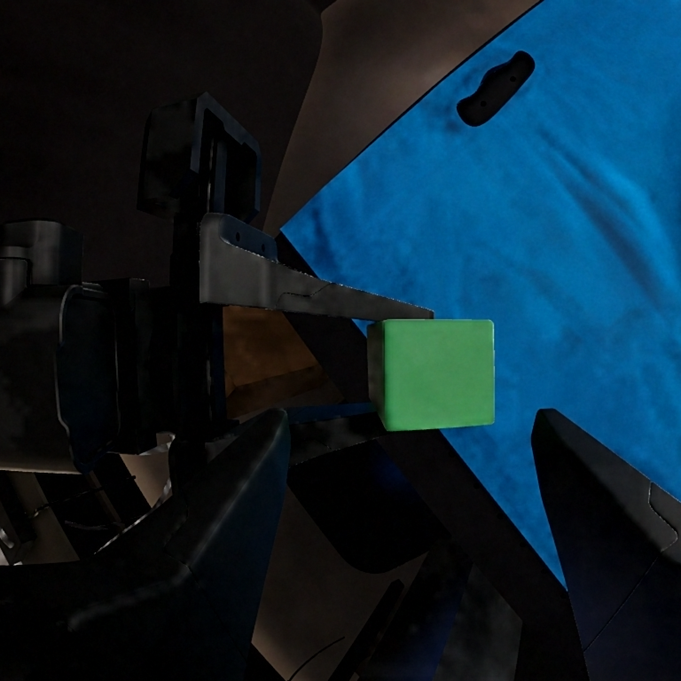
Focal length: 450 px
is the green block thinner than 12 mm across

No.

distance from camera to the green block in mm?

114 mm.

